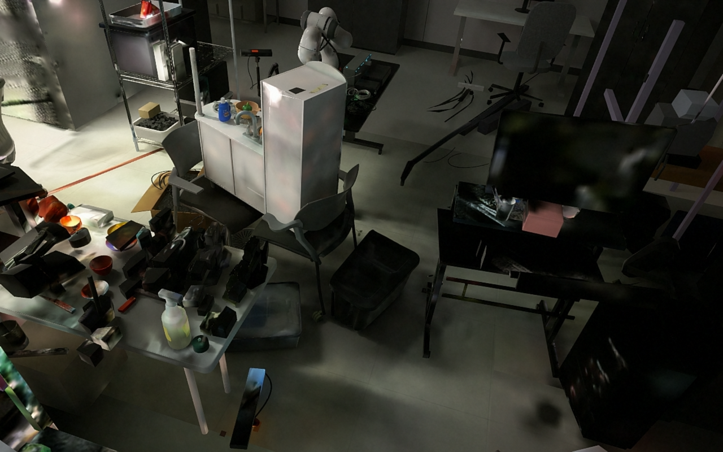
the tall white cabinet located at 314,98 distance from pixel 263,112 (meters) ... 0.3
front-most of the chair located at 325,219, the tall white cabinet located at 314,98 ... tall white cabinet
viewer distance to the black storage box located at 372,266 (meters) ... 2.6
how much farther pixel 198,203 is than pixel 159,375 (meters) ... 0.3
the spray bottle located at 178,316 range from camera (meters) ... 1.6
pixel 263,112 distance from lens (meters) ... 2.1
lens-to-pixel 546,355 distance (meters) ... 2.6
pixel 289,175 camera distance (meters) ... 2.3
